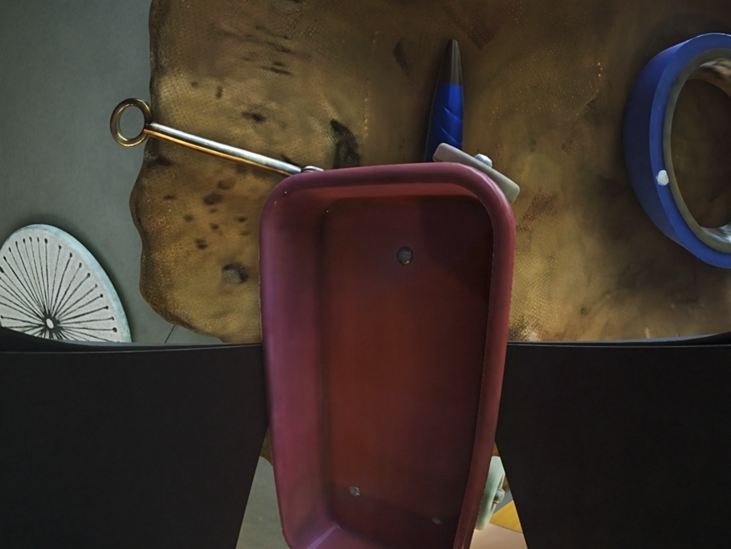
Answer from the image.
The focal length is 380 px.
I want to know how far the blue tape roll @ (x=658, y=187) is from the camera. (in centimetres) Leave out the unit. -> 10.7
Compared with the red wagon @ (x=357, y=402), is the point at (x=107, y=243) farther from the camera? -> Yep.
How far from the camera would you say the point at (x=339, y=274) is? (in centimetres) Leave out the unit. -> 8.6
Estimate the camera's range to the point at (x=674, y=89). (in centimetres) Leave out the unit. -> 9.3
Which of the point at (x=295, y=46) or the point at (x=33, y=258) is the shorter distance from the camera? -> point at (x=295, y=46)
